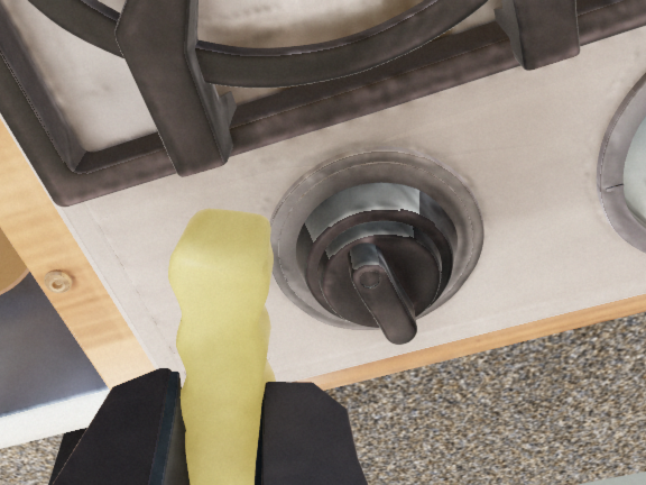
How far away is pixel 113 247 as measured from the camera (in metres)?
0.170

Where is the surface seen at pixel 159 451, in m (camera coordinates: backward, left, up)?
(-0.094, 0.021, -0.027)

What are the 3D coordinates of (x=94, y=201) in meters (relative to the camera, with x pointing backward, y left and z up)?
(-0.163, 0.051, 0.009)

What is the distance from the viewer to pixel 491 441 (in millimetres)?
1040

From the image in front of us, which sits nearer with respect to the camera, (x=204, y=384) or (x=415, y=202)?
(x=204, y=384)

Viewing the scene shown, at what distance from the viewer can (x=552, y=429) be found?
3.379ft

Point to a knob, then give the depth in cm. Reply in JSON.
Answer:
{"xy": [391, 271], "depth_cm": 15.6}

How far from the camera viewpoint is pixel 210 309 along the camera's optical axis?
0.096 meters

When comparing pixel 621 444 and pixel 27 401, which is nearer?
pixel 27 401

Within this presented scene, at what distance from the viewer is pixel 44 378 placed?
23.8 centimetres

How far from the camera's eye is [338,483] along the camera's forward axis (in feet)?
0.298

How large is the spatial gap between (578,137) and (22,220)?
12.9 centimetres

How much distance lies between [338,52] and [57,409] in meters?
0.155

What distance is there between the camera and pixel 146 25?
0.398 ft

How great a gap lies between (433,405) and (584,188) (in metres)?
0.863

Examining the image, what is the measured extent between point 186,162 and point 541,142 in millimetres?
75

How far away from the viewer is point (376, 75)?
14.1cm

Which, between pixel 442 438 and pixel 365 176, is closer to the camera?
pixel 365 176
